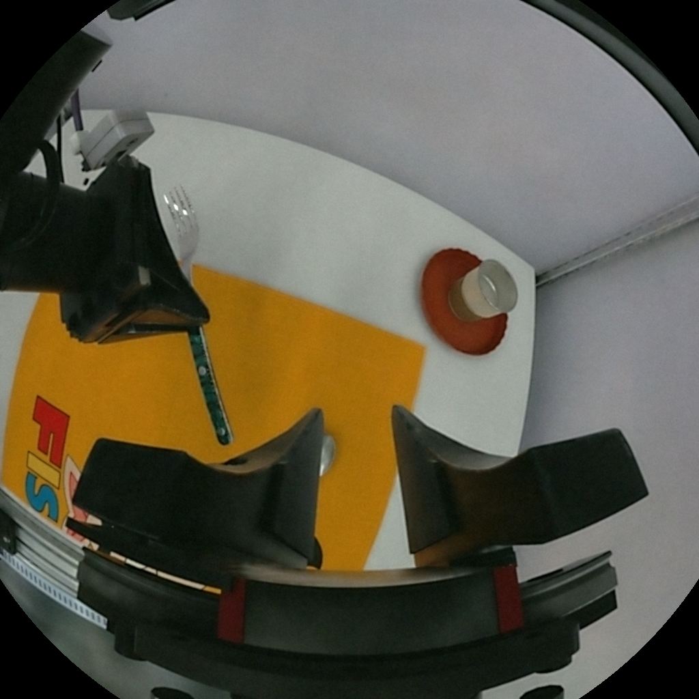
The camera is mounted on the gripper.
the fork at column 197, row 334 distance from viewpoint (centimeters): 19.0
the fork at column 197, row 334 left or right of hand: left
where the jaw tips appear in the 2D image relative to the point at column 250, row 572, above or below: above
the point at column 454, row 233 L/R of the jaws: right
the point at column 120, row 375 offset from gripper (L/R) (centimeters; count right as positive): -27.8
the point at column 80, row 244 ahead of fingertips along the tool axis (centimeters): 1.4
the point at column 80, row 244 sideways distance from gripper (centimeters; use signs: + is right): -12.7
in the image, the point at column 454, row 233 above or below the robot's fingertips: above
